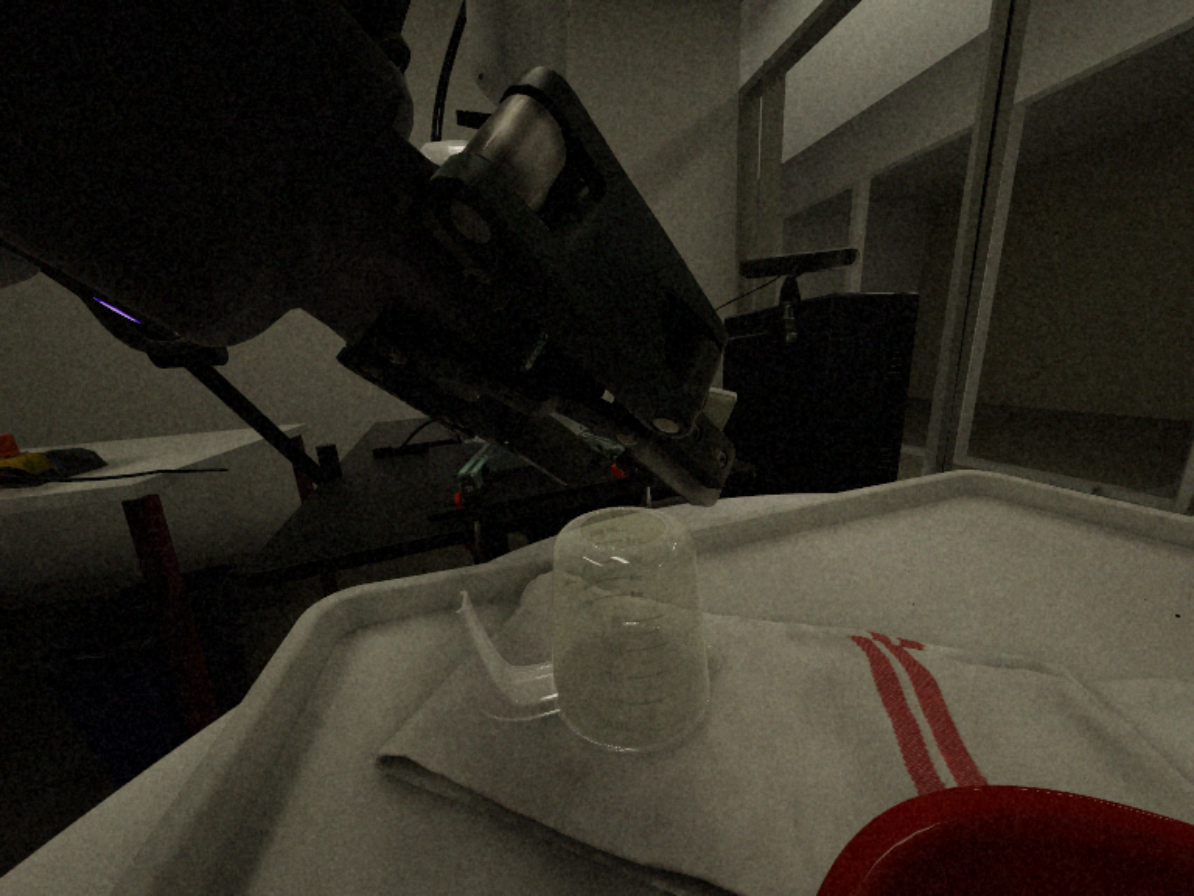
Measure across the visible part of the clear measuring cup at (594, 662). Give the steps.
Physical span ≈ 9.5 cm
Edges: (561, 530), (617, 751)
Span in the image = √((617 − 561)² + (751 − 530)²) = 228 px
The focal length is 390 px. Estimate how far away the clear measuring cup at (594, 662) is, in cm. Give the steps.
Depth = focal length × physical span ÷ span in the image = 390 × 9.5 ÷ 228 = 16.2 cm
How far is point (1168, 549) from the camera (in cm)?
30.7
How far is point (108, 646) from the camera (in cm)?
88.3
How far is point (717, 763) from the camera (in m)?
0.17
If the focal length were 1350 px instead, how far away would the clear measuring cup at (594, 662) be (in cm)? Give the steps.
Depth = focal length × physical span ÷ span in the image = 1350 × 9.5 ÷ 228 = 56.2 cm
